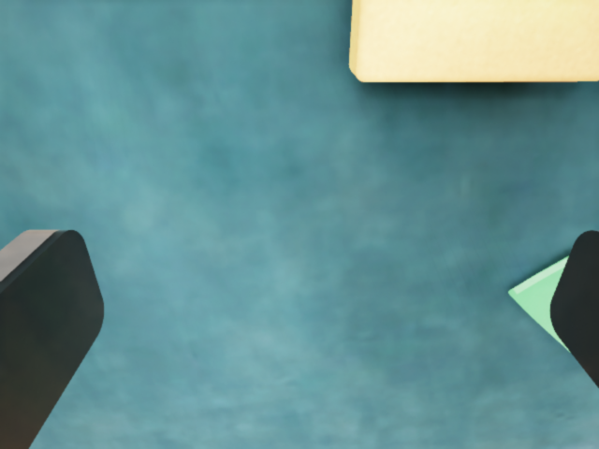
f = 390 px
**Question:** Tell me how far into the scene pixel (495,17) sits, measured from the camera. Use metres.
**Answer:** It's roughly 0.095 metres from the lens.

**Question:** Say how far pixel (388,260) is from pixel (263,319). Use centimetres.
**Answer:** I'd say 5.9 centimetres.

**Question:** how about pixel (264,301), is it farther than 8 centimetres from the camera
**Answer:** Yes

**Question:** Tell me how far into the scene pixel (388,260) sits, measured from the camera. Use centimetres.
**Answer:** 15.4 centimetres.

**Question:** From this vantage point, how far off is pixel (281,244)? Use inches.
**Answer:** It's 5.9 inches away.

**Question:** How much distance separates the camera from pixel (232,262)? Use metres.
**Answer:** It's about 0.155 metres away.

